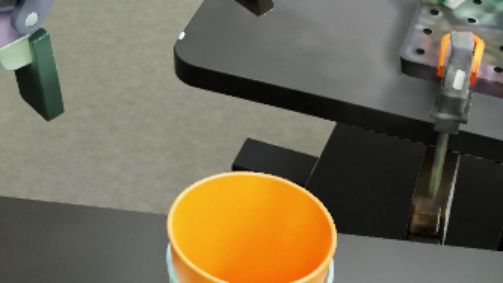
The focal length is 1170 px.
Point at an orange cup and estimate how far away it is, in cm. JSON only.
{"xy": [228, 218], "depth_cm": 58.3}
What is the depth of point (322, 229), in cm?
55.3
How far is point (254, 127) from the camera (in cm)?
192.6
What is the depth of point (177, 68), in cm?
80.7
